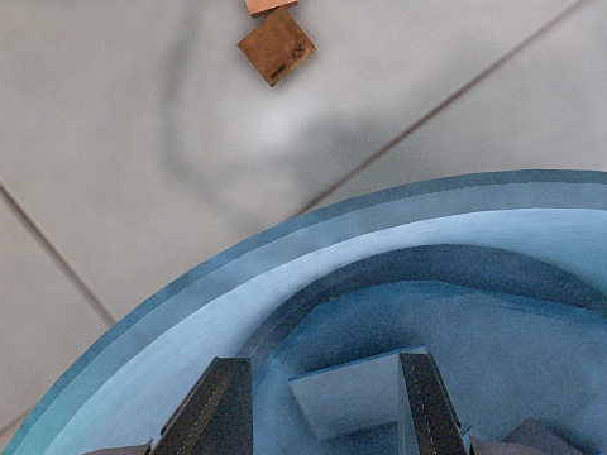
Jaw opening for the brown square block?
A: 28 mm
B: 47 mm
A
Range to the brown square block?
A: 719 mm
B: 213 mm
C: 392 mm
B
